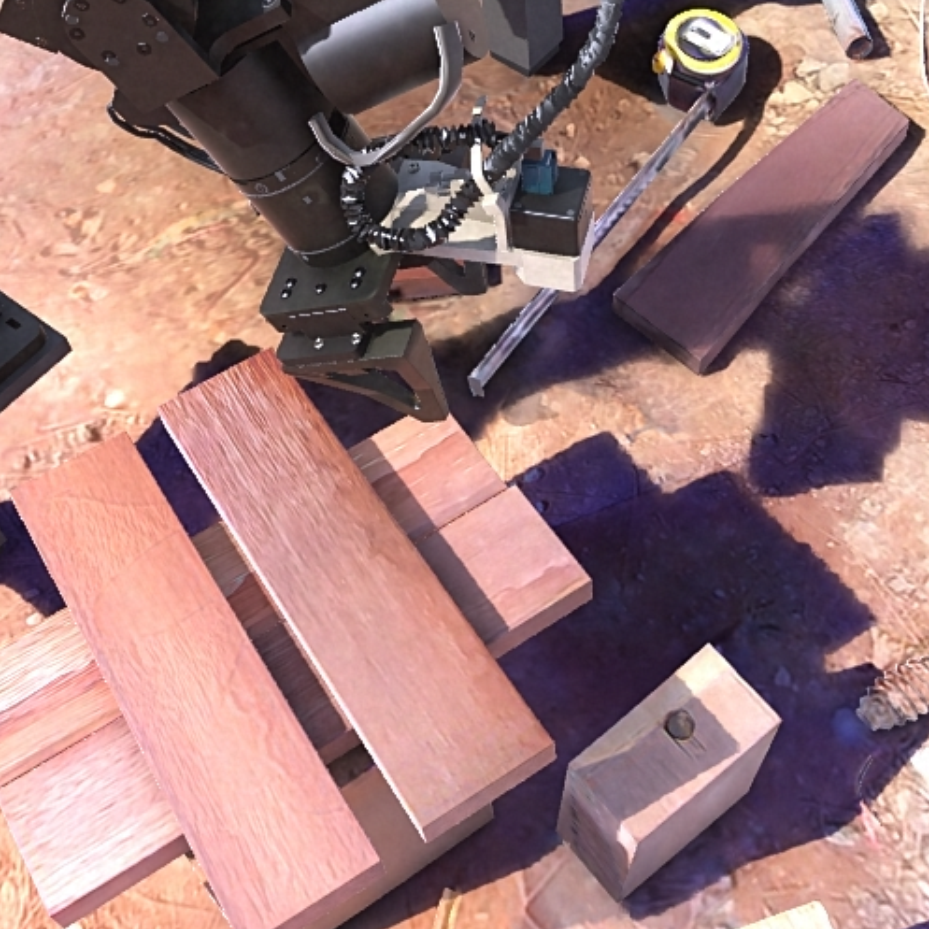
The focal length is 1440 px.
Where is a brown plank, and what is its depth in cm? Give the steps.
Position in the image: (314, 516)
Edge pixels: (290, 626), (415, 547)
Apparent span = √((415 − 290)² + (626 − 547)²) = 148 px
Actual span ≈ 6.5 cm
Distance from the camera = focal length × actual span ÷ apparent span = 1440 × 6.5 ÷ 148 = 63.2 cm
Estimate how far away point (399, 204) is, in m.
0.618
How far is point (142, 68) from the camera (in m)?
0.525
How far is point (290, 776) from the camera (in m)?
0.593
